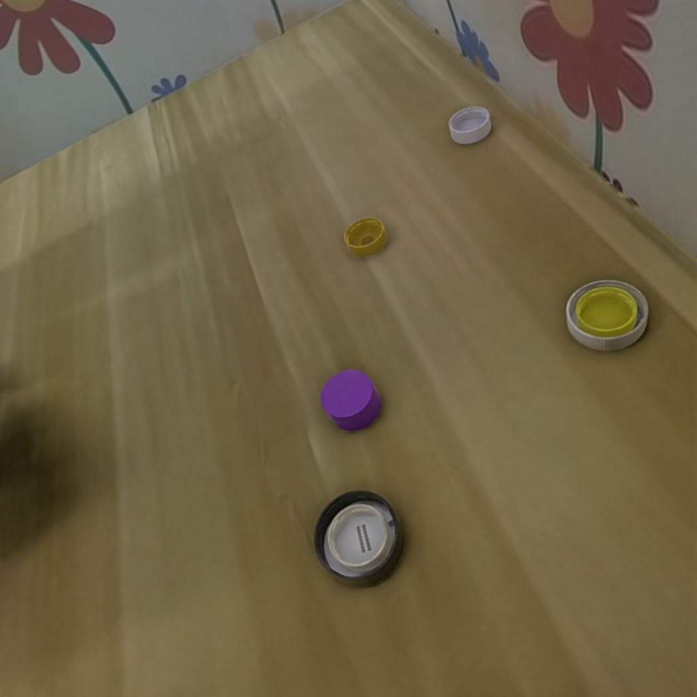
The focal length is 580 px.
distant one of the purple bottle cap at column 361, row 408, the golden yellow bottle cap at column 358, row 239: The golden yellow bottle cap.
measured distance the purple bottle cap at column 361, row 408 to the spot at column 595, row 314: 13.9 cm.
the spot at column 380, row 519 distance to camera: 28.5 cm.
